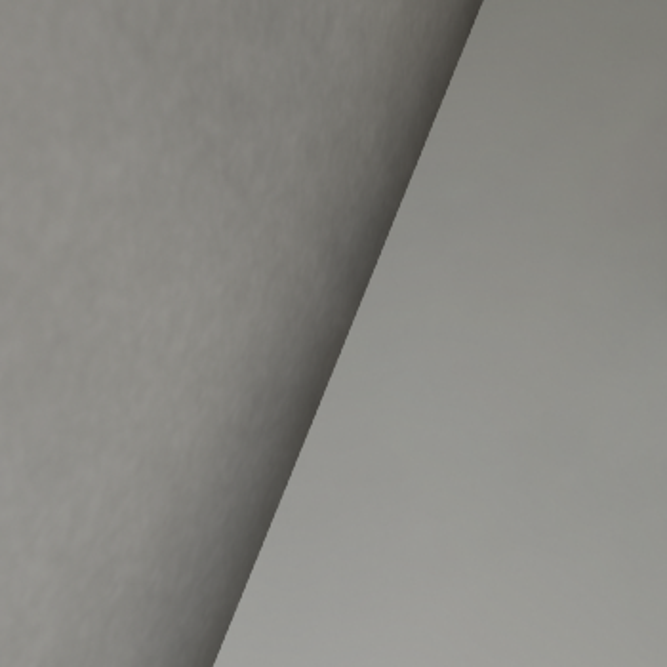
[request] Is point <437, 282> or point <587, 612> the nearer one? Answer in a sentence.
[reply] Point <587, 612> is closer.
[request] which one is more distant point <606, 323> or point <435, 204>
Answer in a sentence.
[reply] The farther one is point <435, 204>.
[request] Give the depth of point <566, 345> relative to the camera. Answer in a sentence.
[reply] Point <566, 345> sits about 20.6 inches away.
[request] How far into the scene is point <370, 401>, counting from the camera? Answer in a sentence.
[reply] I'd say 21.6 inches.
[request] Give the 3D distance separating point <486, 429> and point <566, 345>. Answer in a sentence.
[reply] They're about 3.0 inches apart.
